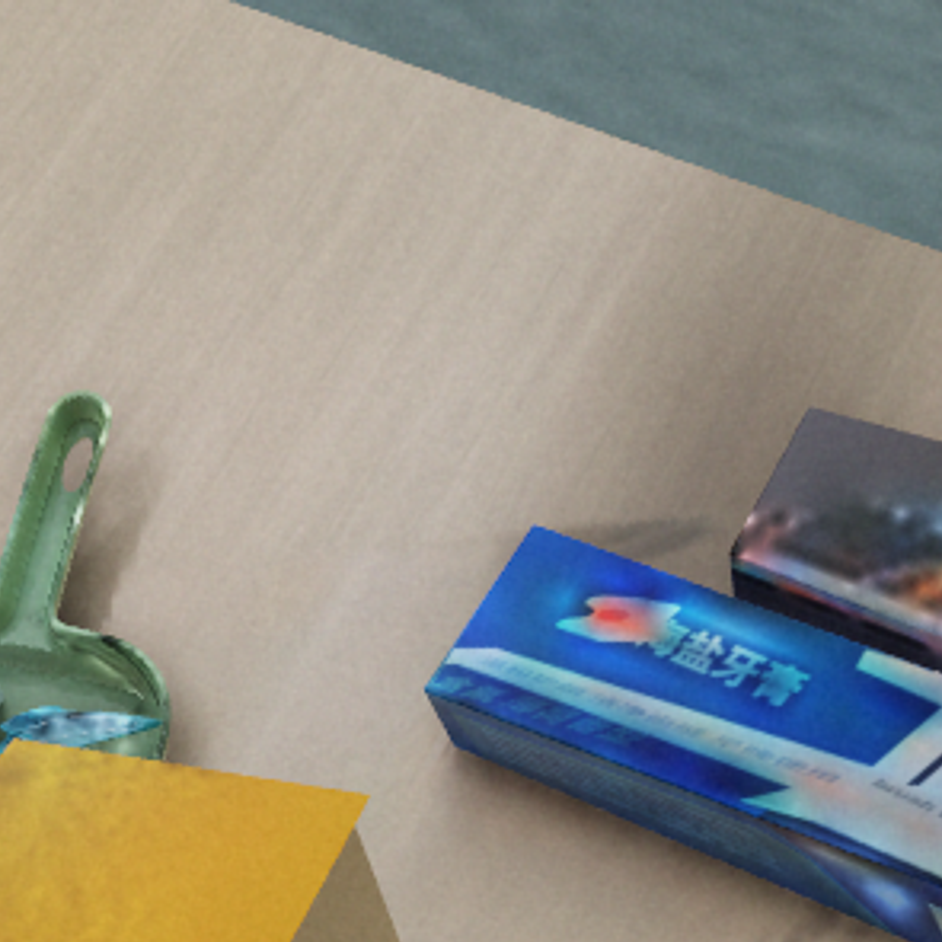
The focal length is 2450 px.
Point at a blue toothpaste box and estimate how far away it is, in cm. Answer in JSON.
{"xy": [630, 732], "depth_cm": 69.4}
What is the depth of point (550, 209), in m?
0.833
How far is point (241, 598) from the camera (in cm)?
77.5
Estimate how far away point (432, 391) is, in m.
0.804
